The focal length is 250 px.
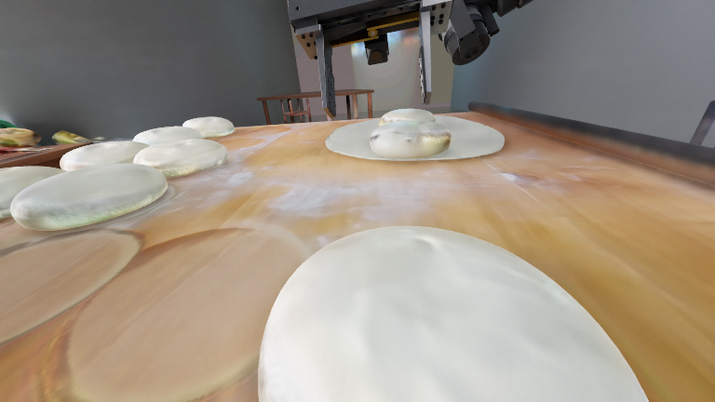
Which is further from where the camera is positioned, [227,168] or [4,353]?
[227,168]

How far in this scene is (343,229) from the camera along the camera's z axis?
0.550 ft

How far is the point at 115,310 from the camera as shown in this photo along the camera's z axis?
0.385ft

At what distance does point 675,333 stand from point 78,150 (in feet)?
1.791

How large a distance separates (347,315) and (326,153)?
0.306 m

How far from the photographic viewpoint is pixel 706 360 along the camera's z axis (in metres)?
0.081

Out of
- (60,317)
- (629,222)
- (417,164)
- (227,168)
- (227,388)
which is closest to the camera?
(227,388)

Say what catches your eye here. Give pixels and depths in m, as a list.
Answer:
- pale rolled dough sheet (464, 144): 0.324 m
- flattened dough ball (123, 181): 0.212 m
- metal rolling pin (689, 155): 0.194 m

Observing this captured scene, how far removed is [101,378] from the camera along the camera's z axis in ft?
0.293

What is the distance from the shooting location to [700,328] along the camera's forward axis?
0.091 meters

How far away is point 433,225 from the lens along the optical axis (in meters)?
0.164

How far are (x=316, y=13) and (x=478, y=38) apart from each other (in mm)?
314

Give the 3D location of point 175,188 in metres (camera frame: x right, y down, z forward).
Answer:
(-0.194, -0.013, 0.262)

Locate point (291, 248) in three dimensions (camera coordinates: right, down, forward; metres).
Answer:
(-0.040, 0.030, 0.152)

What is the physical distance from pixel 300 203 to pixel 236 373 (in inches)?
5.32

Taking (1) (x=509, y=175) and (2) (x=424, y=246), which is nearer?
(2) (x=424, y=246)

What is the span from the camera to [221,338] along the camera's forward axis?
0.329ft

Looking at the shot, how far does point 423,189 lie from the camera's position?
0.217 metres
